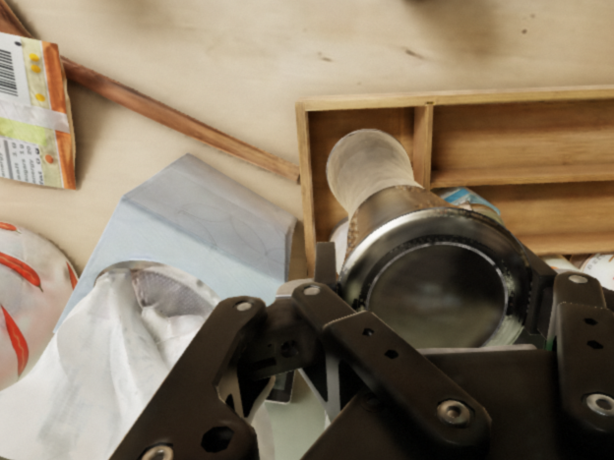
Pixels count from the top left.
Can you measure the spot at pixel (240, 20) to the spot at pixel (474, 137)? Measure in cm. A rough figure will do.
21 cm.
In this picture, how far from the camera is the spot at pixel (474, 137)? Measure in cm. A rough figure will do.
34 cm.
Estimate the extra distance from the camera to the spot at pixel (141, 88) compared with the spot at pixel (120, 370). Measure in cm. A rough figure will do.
13 cm.
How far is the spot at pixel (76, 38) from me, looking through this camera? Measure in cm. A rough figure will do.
34 cm.
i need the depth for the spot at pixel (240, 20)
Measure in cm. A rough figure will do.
33 cm.
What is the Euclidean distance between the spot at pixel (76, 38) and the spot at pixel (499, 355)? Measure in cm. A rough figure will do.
38 cm.
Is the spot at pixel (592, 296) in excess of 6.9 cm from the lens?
Yes.
